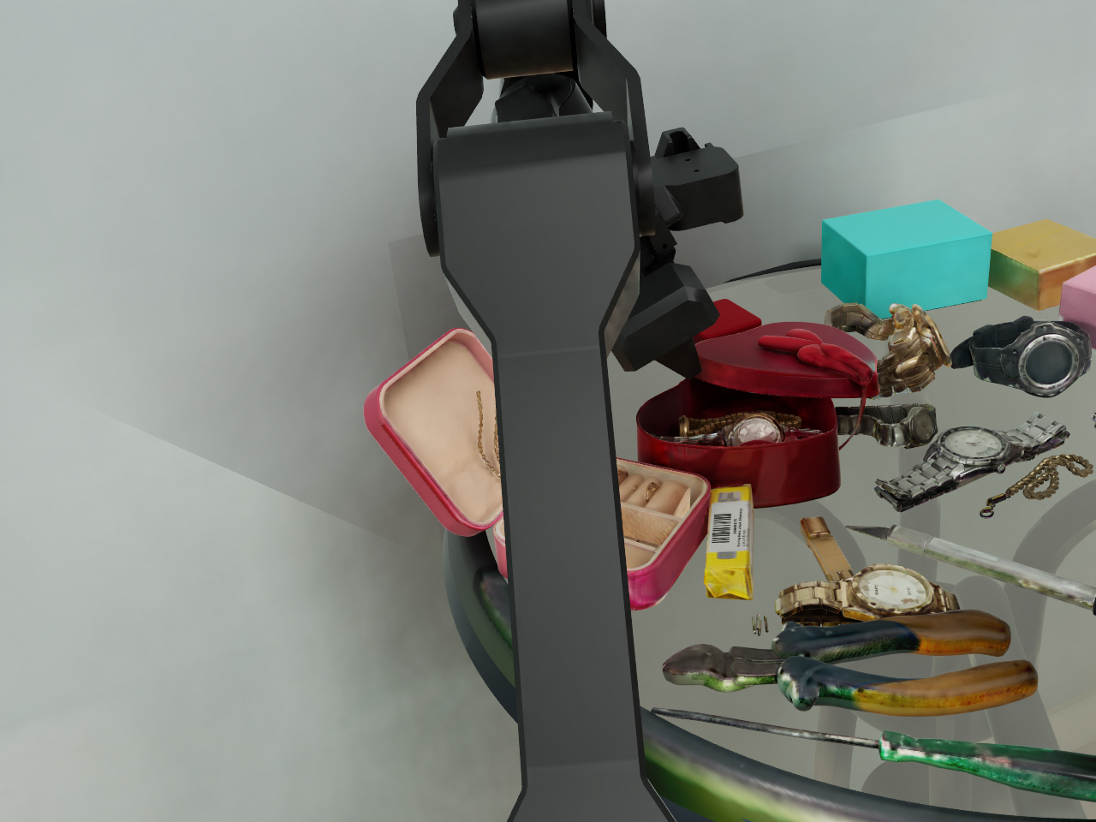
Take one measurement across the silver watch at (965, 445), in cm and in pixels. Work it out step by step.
Physical size: about 3.7 cm
Opposite edges: (958, 426), (978, 478)
Size in the image = sqrt((978 - 958)^2 + (478 - 426)^2) = 56 px
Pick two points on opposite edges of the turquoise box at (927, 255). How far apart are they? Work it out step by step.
Physical size: about 14.0 cm
Opposite edges: (821, 274), (991, 244)
Size in the image = sqrt((991 - 821)^2 + (274 - 244)^2) = 173 px
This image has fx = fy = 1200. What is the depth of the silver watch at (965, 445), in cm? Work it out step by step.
Depth = focal length * physical size / size in the image = 1200 * 3.7 / 56 = 79.3 cm
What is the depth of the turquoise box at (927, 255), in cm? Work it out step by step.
Depth = focal length * physical size / size in the image = 1200 * 14.0 / 173 = 97.1 cm
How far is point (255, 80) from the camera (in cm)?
85.0
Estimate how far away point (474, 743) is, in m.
1.176
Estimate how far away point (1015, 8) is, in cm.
108.7
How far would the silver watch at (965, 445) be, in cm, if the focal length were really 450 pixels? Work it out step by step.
Depth = focal length * physical size / size in the image = 450 * 3.7 / 56 = 29.7 cm
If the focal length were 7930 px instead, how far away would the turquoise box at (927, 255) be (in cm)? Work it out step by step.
Depth = focal length * physical size / size in the image = 7930 * 14.0 / 173 = 641.7 cm
